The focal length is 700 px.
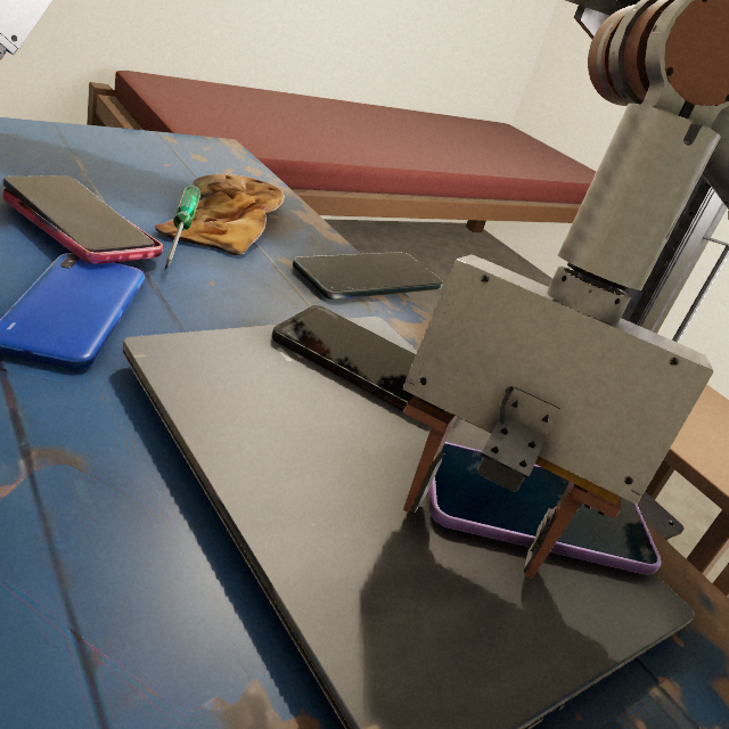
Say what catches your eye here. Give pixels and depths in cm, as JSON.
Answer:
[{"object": "dark phone screen", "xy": [68, 211], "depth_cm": 67.9}, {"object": "blue phone", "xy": [59, 319], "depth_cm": 54.5}, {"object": "yellow brown cloth", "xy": [227, 219], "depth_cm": 78.3}, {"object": "green handled screwdriver", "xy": [185, 223], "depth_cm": 73.2}]

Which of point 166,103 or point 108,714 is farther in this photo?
point 166,103

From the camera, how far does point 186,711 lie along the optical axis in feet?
1.075

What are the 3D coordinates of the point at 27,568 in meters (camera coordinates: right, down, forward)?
(-0.177, 0.107, 0.368)

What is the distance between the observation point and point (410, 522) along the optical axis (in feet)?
1.452

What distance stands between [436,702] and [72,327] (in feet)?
1.247

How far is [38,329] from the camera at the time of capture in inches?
20.72

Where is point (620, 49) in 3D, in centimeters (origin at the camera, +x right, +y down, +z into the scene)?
(13.6, -16.7, 37.2)

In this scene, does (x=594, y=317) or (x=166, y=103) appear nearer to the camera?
(x=594, y=317)

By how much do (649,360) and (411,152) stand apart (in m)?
2.003

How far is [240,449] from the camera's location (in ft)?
1.495

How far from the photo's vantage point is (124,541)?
0.398m

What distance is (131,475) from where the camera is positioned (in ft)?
1.450

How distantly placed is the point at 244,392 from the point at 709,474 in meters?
0.985

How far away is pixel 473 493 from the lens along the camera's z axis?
46.9 centimetres

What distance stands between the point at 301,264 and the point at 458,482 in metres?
0.348

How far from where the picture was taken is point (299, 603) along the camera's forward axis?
0.367m

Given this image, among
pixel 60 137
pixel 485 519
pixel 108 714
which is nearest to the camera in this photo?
pixel 108 714
